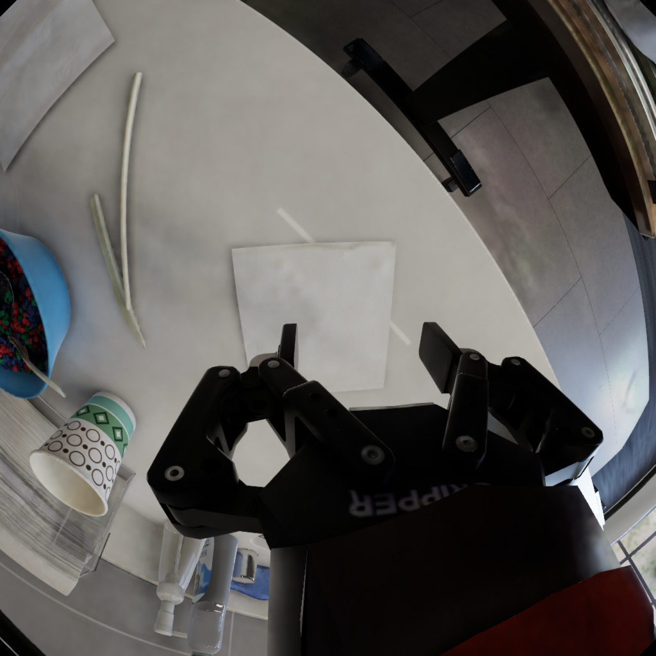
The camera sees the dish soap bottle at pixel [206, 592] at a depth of 28.9 cm.
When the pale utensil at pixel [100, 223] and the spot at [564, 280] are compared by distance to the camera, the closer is the pale utensil at pixel [100, 223].
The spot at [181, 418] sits 8.5 cm from the camera.
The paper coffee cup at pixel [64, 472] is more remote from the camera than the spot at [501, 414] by 9.5 cm.
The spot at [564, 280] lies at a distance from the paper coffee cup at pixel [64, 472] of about 174.5 cm.
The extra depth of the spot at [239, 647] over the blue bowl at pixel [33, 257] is 13.1 cm.
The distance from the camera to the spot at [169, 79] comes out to 16.3 cm.
